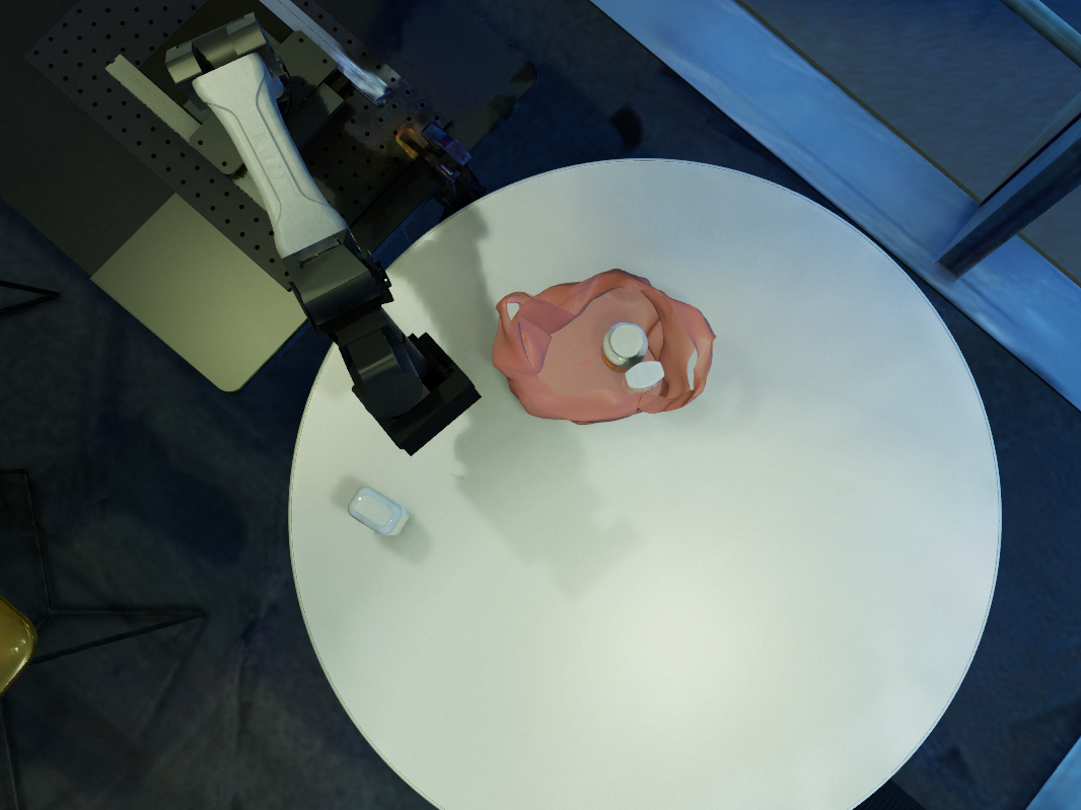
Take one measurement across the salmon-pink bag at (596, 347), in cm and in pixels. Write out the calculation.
Actual size ≈ 26.4 cm
Edges: (495, 366), (710, 327)
Size in the image = √((710 - 495)² + (366 - 327)²) = 219 px
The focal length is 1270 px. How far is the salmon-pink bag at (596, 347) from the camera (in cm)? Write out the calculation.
Distance from the camera = focal length × actual size / size in the image = 1270 × 26.4 / 219 = 153.1 cm
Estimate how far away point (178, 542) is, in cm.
260.5
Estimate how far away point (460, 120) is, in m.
1.670
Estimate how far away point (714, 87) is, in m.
2.807
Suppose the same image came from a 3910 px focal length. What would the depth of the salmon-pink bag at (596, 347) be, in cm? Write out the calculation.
Distance from the camera = focal length × actual size / size in the image = 3910 × 26.4 / 219 = 471.3 cm
